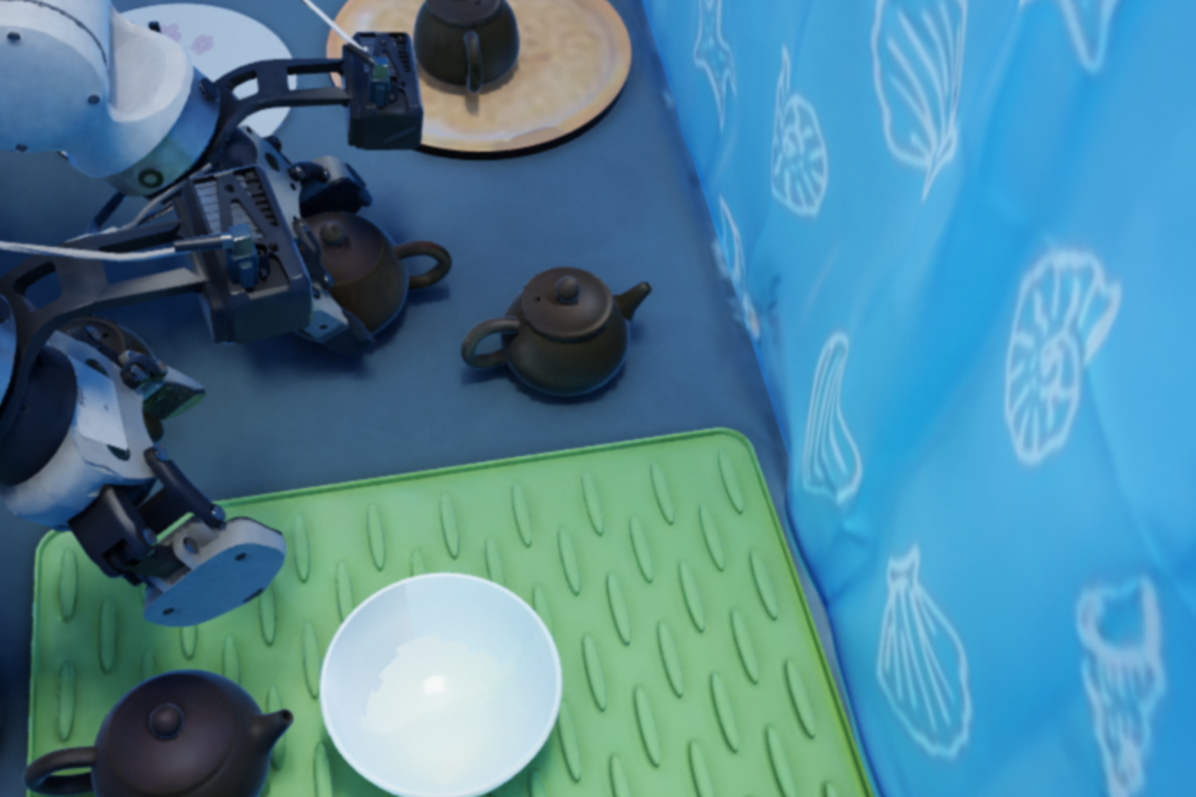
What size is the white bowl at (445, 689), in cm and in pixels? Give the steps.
True size ≈ 11.1 cm
Edge pixels: (356, 771), (525, 602)
Apparent size = √((525 - 356)² + (771 - 602)²) = 239 px
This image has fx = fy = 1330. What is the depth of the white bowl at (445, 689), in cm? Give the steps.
Distance from the camera = focal length × true size / apparent size = 1330 × 11.1 / 239 = 61.8 cm
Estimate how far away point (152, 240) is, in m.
0.502
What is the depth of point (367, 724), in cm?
64.4
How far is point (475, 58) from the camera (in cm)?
90.2
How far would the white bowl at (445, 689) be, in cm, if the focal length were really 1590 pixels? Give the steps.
Distance from the camera = focal length × true size / apparent size = 1590 × 11.1 / 239 = 73.8 cm
